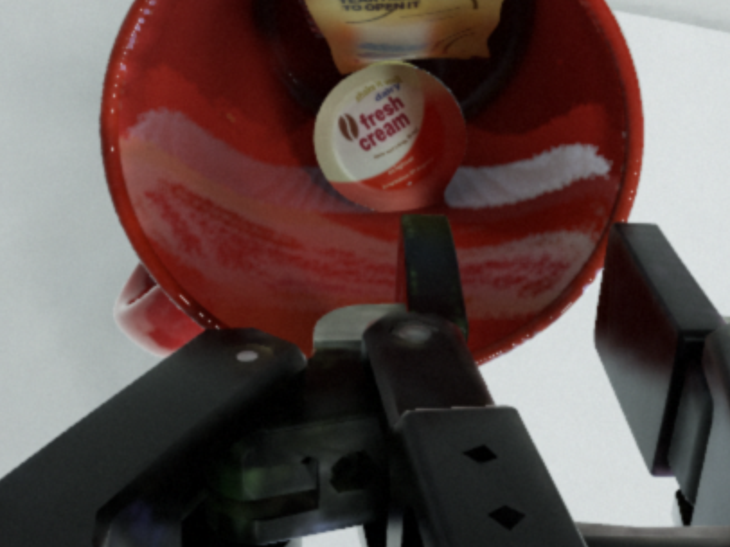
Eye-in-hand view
Along the hand's up/down axis, how far is the surface at column 633, row 179 from the gripper's pointing line? No need to be exact.
Answer:
Up: 1cm.
Estimate the sideways and vertical offset of the yellow packet at column 376, row 36 from the gripper's line of sight.
A) left: 2cm / up: 2cm
B) right: 2cm / up: 2cm
Answer:
A
sideways + vertical offset from gripper axis to the surface at column 700, row 24
A) left: 6cm / up: 1cm
B) right: 6cm / up: 1cm
Answer:
B
Left of the end effector or right of it, where's the surface at column 633, row 179?
A) left
B) right
Answer:
B
After going 19cm forward, am I still short of the yellow packet at column 376, row 36?
A) Yes
B) No
Answer:
B
